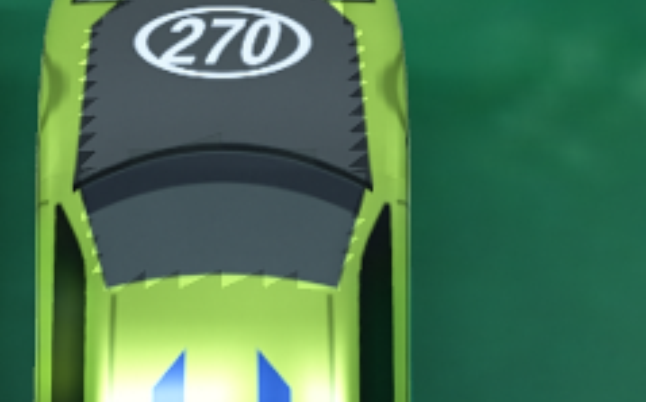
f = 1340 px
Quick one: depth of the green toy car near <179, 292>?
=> 17.2 centimeters
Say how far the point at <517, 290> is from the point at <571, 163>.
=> 2.8 centimeters
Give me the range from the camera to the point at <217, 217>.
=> 18.0 centimeters
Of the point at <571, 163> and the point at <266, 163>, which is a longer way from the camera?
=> the point at <571, 163>
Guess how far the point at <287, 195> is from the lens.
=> 18.4 centimeters
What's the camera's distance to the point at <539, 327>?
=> 25.7 centimeters
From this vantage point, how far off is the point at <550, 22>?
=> 27.4 centimeters
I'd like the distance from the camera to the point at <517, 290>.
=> 25.9 centimeters
